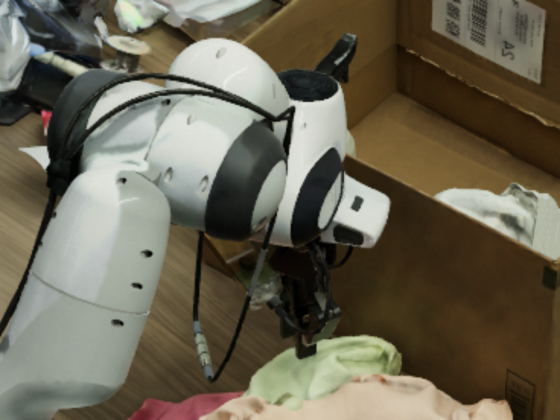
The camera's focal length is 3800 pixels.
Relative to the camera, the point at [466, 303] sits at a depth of 12.9 feet.
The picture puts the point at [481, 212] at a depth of 13.2 feet.
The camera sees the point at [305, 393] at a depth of 13.0 feet.
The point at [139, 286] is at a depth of 10.7 feet.
